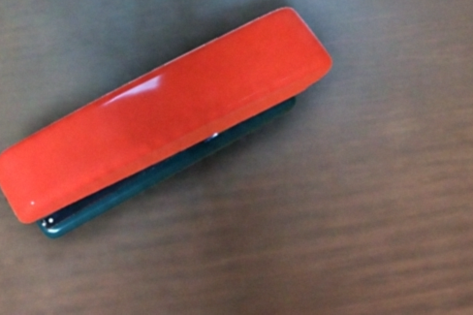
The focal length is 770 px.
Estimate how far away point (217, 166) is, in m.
0.25
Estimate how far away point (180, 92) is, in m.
0.22
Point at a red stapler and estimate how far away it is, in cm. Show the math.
Position in the image: (133, 123)
Edges: (10, 205), (315, 37)
Span in pixels = √((315 - 10)² + (205 - 37)²) = 348 px
Physical span ≈ 10.0 cm
Distance from the camera = focal length × physical span / span in pixels = 770 × 10.0 / 348 = 22.1 cm
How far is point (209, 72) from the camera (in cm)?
22.0
